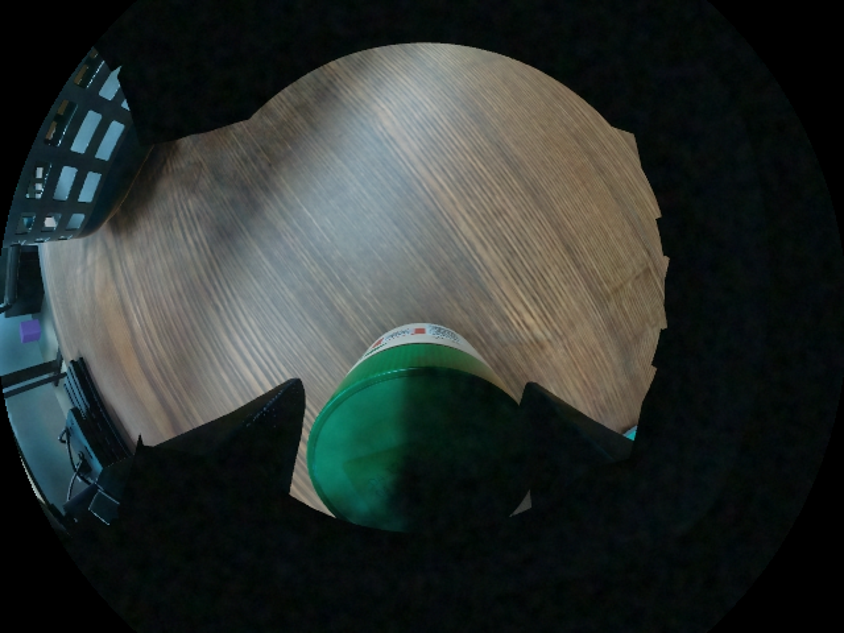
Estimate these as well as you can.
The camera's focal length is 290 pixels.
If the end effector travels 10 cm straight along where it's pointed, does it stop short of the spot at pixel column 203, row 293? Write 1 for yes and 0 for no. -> 0
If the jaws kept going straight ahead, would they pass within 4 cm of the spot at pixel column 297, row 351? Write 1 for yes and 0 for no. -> 0
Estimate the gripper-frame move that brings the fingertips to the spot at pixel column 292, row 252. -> 6.8 cm left; 3.8 cm up; 6.8 cm forward
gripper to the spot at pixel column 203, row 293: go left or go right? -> left
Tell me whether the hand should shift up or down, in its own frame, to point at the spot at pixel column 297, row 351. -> down
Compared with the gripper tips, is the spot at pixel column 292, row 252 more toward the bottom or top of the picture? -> top
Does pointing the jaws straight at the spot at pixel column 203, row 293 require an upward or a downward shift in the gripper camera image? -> up
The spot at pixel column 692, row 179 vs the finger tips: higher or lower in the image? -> higher
